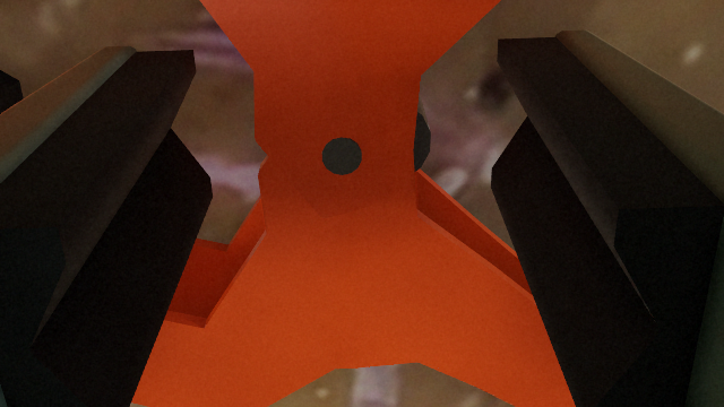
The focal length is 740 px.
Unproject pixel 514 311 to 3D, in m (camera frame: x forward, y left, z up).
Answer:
(0.112, -0.023, -0.016)

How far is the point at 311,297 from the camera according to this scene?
4.14 inches

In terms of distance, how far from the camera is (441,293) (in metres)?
0.11

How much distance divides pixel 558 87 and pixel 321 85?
2.9 cm

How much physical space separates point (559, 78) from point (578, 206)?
14mm

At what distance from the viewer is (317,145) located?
3.74 inches

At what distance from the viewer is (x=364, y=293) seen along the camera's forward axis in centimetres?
10.5

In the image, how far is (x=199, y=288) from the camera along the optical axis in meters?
0.13

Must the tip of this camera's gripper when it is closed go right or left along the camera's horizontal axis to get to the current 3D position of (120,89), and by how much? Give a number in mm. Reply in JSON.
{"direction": "left", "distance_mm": 25}

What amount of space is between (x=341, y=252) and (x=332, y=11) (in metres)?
0.03

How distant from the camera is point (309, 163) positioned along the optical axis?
0.315 ft

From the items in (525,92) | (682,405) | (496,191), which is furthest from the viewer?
(496,191)

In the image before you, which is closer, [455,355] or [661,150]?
[661,150]

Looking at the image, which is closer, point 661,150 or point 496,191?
point 661,150

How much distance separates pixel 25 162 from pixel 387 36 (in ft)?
0.15

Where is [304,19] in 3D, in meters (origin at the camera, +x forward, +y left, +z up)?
(0.088, 0.007, 0.022)

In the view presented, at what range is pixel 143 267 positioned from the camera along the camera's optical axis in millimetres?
78

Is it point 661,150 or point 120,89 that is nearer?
point 661,150

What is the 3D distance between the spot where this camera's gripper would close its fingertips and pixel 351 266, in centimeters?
2.0

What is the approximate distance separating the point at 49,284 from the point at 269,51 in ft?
0.14

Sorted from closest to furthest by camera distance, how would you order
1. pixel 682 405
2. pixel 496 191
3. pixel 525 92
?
pixel 682 405 → pixel 525 92 → pixel 496 191

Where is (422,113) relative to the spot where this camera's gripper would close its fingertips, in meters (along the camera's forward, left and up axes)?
(-0.003, -0.010, 0.000)

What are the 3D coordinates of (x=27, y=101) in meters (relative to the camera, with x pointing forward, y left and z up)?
(0.076, 0.034, 0.010)

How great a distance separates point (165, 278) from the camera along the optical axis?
8.1cm

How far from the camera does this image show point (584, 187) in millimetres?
60

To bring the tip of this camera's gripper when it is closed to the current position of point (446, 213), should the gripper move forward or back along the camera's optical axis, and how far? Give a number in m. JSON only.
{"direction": "forward", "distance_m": 0.019}
